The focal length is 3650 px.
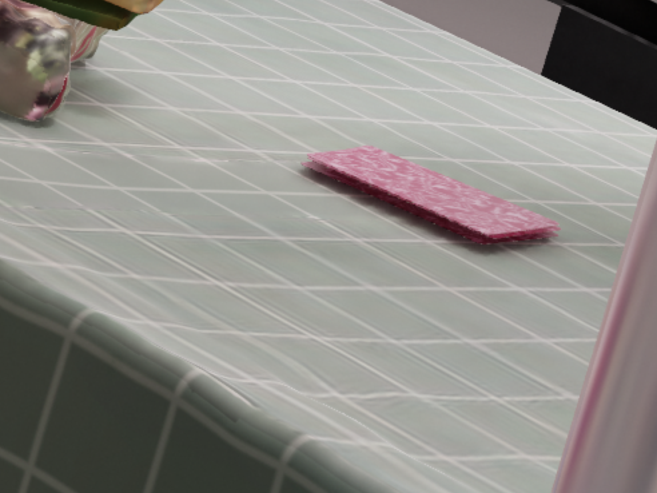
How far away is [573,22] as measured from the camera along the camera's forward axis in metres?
1.930

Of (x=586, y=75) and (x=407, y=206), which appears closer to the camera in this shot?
(x=407, y=206)

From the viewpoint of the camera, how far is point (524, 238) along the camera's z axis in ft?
4.499

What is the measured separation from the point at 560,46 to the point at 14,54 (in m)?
0.653

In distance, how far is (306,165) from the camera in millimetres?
1386

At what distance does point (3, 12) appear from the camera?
1.326m

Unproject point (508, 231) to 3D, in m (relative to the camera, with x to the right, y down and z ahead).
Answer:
(0.066, -0.005, 1.352)

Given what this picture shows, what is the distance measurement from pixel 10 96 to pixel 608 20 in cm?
65.2

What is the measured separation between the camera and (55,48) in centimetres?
132.9

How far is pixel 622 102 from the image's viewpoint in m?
1.901

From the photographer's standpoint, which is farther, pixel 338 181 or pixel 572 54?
pixel 572 54

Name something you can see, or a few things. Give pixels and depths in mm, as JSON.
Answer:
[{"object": "playing card", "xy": [435, 193], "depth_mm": 1379}]

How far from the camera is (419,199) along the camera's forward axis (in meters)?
1.361

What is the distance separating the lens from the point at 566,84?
193.2 centimetres

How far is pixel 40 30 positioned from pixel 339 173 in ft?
0.428

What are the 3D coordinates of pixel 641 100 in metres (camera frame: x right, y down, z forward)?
(0.162, -0.075, 1.891)

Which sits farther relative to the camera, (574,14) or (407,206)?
(574,14)

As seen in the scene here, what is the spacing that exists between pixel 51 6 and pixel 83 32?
0.060 meters
